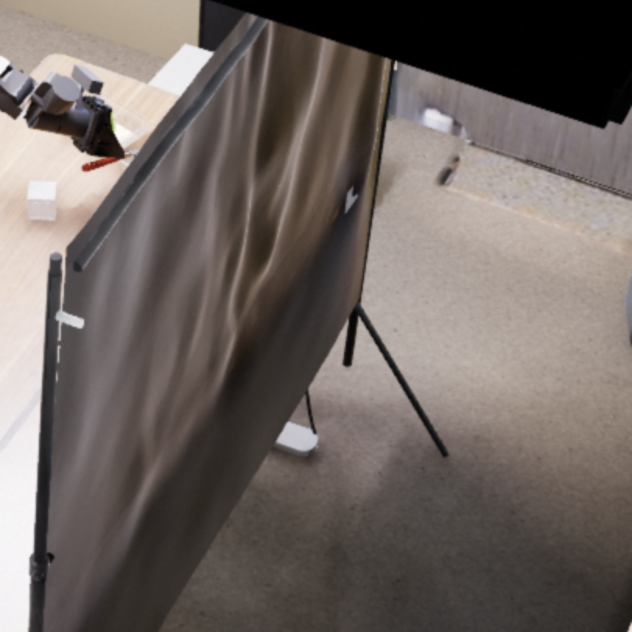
Judging from the image, how far is point (63, 407) from the white cube at (45, 209) in m? A rough figure will do. Leave out the unit. Answer: 1.2
how far away is the white cube at (45, 209) from the camera in this shot
In m, please. A rough figure will do. Leave out the unit. Answer: 3.9
How far does point (63, 399) lie from the point of view of this shot in m? A rough figure will do. Leave out the unit. Answer: 2.8
distance from camera to point (315, 139) in m? A rough figure will do. Leave out the unit. Answer: 3.8
how far away is point (442, 212) from the camera in this shot
In m, please. A rough figure will do. Leave out the unit. Answer: 5.4
I'd like the distance from the camera to point (63, 407). In m, please. A rough figure will do. Leave out the unit. Answer: 2.8
Tell me the distance from the viewpoint to point (231, 431). In m, please. A rough figure will do. Leave out the unit. Answer: 3.9
